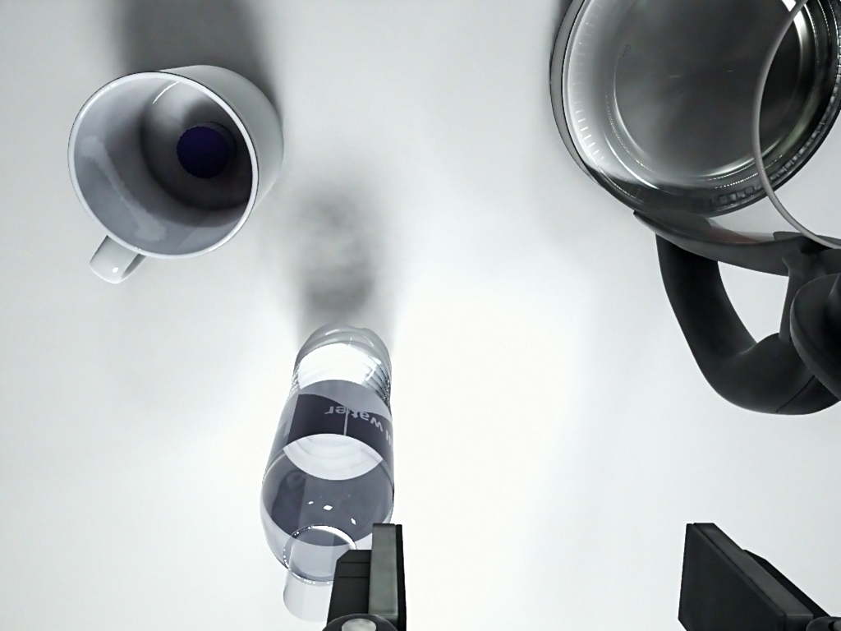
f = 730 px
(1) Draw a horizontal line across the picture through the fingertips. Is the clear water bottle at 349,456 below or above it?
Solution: In the picture, the clear water bottle at 349,456 is above the fingertips.
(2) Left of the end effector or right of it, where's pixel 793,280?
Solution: Right, I think.
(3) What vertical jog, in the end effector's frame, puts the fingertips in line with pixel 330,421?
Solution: In the gripper's frame, the vertical correction needed to align with pixel 330,421 is 2.0 cm down.
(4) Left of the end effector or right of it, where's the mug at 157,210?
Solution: Left, I think.
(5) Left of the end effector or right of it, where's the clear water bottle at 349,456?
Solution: Left, I think.
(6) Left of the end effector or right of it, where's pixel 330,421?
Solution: Left, I think.
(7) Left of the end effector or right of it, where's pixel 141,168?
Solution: Left, I think.
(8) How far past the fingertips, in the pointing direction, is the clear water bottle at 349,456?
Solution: 16.5 cm.
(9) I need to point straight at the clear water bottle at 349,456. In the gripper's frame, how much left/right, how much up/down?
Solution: Move 5.1 cm to the left and 3.0 cm down.
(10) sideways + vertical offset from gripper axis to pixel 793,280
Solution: Aligning the claw with pixel 793,280 in the gripper's own frame takes 11.8 cm to the right and 5.2 cm up.
